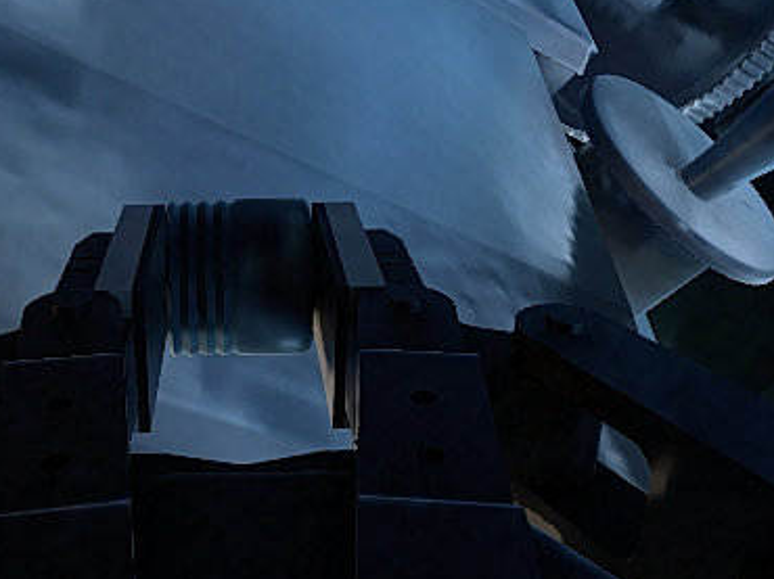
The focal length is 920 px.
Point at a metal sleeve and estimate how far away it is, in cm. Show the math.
Pixel: (241, 243)
Edges: (239, 198), (239, 355)
Apparent span = 355 - 198 = 157 px
Actual span ≈ 2.8 cm
Depth = focal length * actual span / apparent span = 920 * 2.8 / 157 = 16.4 cm
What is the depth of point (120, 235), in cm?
14.0
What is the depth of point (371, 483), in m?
0.074
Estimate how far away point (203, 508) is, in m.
0.080
